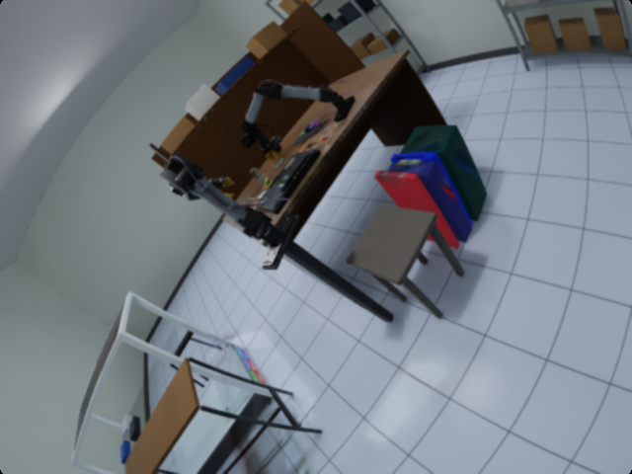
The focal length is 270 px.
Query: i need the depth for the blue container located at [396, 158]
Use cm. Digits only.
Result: 117
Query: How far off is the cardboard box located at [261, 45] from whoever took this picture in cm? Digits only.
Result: 143
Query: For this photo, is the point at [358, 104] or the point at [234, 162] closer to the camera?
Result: point at [358, 104]
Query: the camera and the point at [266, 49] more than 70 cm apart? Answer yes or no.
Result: yes
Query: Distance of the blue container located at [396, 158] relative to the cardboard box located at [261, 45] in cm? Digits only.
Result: 117
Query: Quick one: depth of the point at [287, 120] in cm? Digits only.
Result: 180
